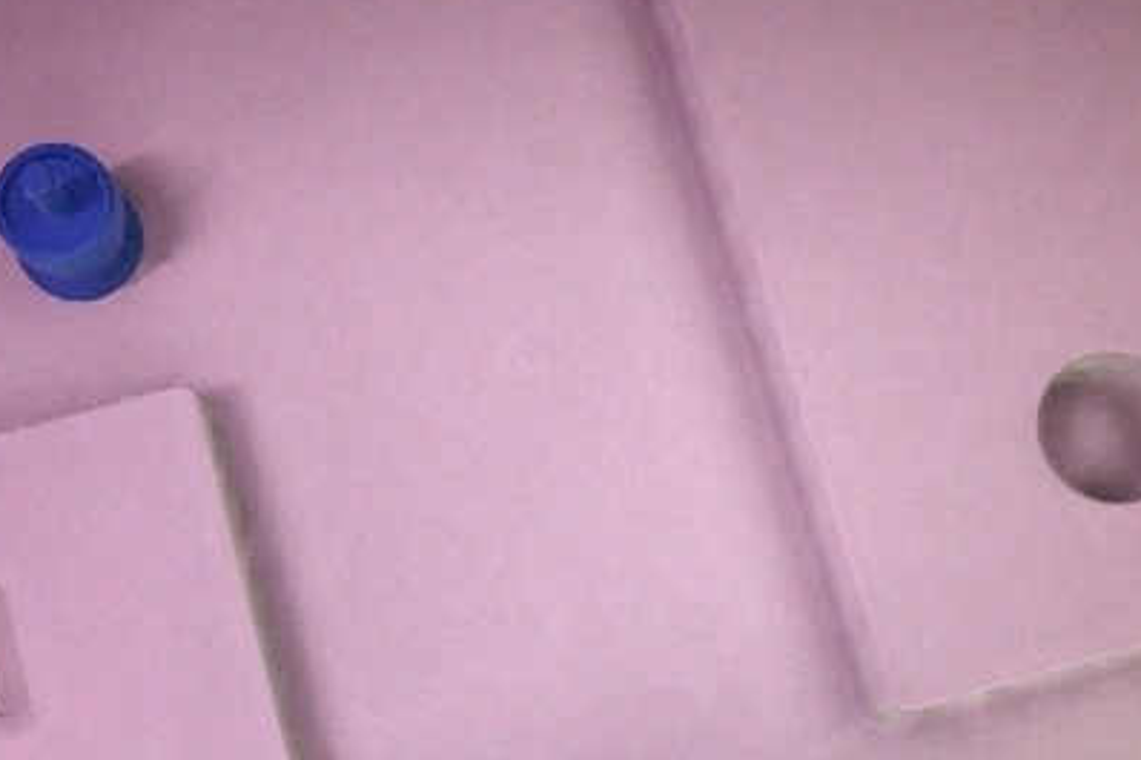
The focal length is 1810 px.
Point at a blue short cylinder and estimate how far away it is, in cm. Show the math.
Pixel: (90, 262)
Edge pixels: (21, 152), (114, 292)
Size in pixels = sqrt((114 - 21)^2 + (292 - 152)^2) = 168 px
Physical size ≈ 1.9 cm
Depth = focal length * physical size / size in pixels = 1810 * 1.9 / 168 = 20.5 cm
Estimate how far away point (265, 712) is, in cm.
19.5
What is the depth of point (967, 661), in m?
0.192
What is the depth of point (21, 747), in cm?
19.4
